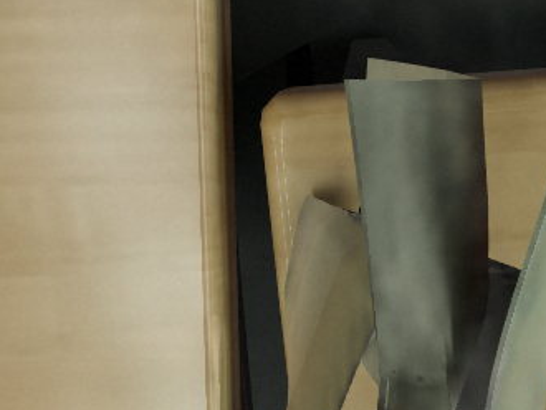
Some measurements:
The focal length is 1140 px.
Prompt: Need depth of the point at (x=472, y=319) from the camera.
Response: 18.5cm

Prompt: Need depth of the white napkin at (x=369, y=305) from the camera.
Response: 19.3cm

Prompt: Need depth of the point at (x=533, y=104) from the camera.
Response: 32.1cm

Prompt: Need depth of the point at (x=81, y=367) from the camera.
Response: 34.4cm

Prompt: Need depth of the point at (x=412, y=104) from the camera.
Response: 16.5cm

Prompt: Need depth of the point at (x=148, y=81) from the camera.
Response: 32.8cm

